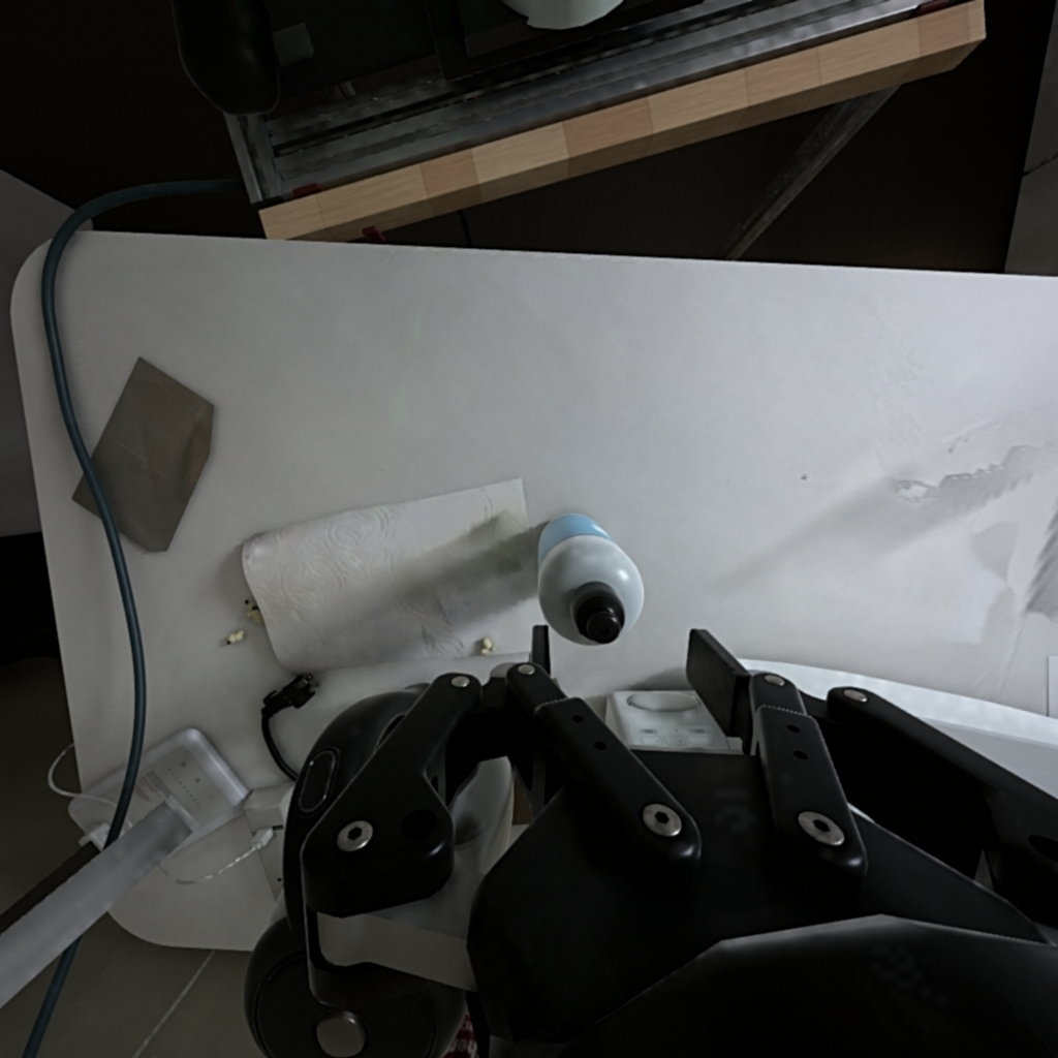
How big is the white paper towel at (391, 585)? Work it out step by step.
Real span ≈ 27.4 cm
Opposite edges: (259, 607), (534, 563)
Apparent span = √((534 − 259)² + (607 − 563)²) = 278 px
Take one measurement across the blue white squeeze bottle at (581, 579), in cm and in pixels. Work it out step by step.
Real span ≈ 6.0 cm
Opposite edges: (538, 579), (641, 579)
Apparent span = 641 − 538 = 103 px
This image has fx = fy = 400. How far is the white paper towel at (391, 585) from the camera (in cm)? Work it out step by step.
Distance = focal length × real span ÷ apparent span = 400 × 27.4 ÷ 278 = 39.4 cm
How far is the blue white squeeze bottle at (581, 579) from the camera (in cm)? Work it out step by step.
Distance = focal length × real span ÷ apparent span = 400 × 6.0 ÷ 103 = 23.3 cm
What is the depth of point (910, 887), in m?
0.062
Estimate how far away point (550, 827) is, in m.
0.070
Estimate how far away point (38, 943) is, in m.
0.256
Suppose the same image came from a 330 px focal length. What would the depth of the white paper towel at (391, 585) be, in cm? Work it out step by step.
Distance = focal length × real span ÷ apparent span = 330 × 27.4 ÷ 278 = 32.5 cm
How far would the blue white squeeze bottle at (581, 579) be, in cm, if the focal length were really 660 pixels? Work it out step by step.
Distance = focal length × real span ÷ apparent span = 660 × 6.0 ÷ 103 = 38.4 cm
